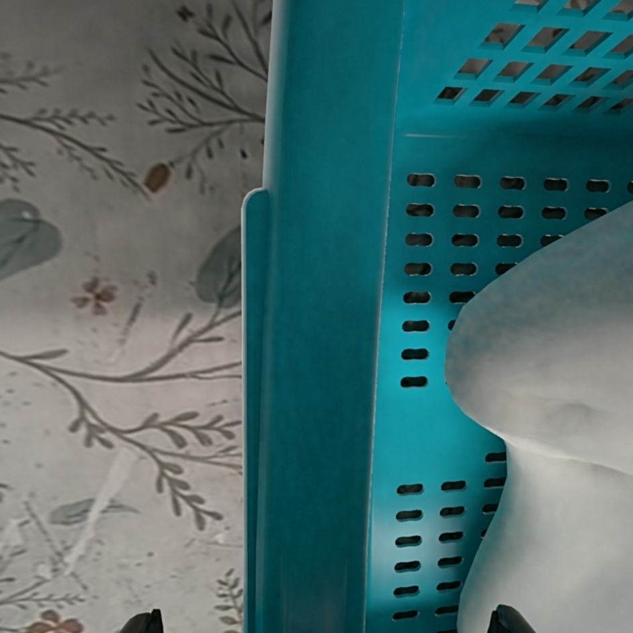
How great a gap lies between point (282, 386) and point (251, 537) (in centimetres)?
2.0

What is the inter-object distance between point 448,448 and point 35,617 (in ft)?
0.447

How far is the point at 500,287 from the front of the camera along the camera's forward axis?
5.41 inches

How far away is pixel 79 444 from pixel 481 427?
0.409ft

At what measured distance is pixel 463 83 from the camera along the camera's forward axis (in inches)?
5.60

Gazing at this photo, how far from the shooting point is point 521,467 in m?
0.156

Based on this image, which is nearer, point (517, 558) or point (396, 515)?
point (517, 558)

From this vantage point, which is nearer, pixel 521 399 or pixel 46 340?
pixel 521 399

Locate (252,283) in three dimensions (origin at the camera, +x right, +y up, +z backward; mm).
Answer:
(-7, 4, -63)

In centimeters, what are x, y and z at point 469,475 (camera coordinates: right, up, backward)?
(5.1, -5.3, -18.7)

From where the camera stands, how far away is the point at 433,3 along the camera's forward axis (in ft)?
0.353

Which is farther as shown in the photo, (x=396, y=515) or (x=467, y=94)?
(x=396, y=515)

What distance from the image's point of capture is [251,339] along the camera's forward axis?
0.209 feet

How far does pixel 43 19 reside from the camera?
0.487 feet

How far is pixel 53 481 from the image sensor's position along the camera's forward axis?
0.166 meters

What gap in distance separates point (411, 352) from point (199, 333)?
0.220 feet

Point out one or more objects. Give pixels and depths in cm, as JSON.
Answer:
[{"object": "teal plastic basket", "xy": [425, 19], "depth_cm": 11.2}]

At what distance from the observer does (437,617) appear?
192 mm
